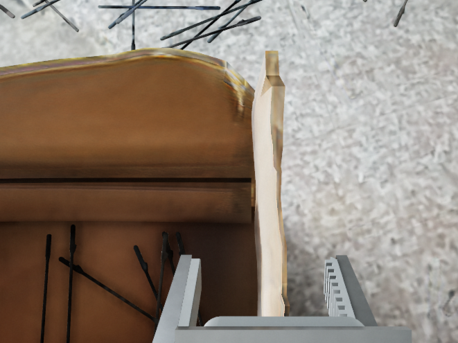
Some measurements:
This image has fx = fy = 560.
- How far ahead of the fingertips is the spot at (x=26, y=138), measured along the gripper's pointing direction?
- About 0.150 m.
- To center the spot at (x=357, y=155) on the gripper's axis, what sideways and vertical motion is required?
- Right: 0.094 m, down: 0.062 m.
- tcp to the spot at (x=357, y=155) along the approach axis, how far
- About 0.316 m.
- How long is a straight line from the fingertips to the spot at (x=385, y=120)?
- About 0.358 m.
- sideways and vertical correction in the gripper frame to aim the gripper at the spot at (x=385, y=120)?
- Right: 0.122 m, down: 0.034 m.
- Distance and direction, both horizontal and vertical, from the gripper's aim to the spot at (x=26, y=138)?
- Left: 0.135 m, up: 0.002 m.
